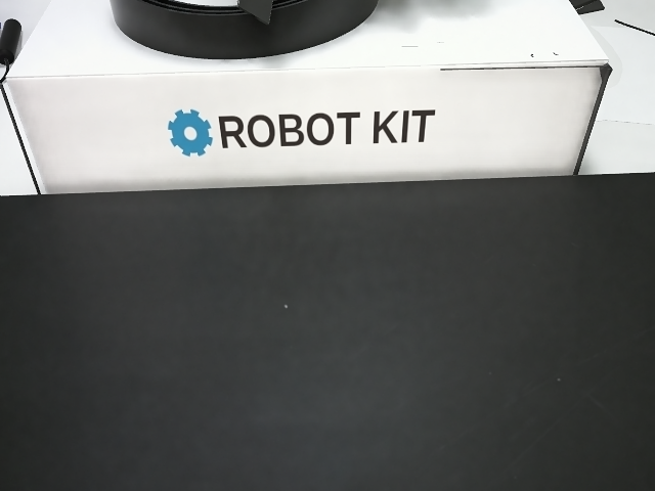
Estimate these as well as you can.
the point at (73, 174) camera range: 54.8 cm
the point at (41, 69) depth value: 49.8 cm
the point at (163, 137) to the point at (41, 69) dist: 9.5 cm
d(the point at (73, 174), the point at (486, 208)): 31.4 cm
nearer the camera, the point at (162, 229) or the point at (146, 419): The point at (146, 419)
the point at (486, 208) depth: 51.4 cm
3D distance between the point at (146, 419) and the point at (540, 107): 34.9 cm
